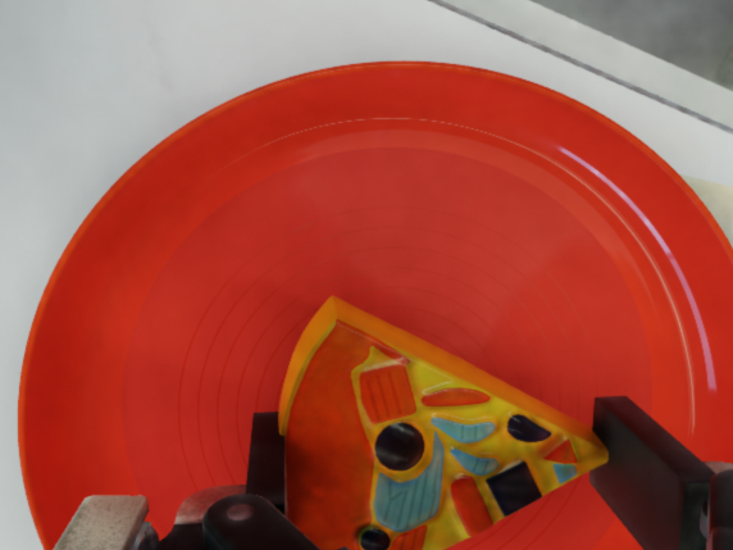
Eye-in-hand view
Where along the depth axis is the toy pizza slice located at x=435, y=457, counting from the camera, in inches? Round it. 6 in
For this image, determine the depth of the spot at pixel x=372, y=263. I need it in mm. 189 mm
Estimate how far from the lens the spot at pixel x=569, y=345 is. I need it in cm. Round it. 20 cm
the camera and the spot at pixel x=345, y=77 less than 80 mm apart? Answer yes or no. No
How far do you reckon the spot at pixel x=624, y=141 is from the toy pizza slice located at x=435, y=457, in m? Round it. 0.08 m
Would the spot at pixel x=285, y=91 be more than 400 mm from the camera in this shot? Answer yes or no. No
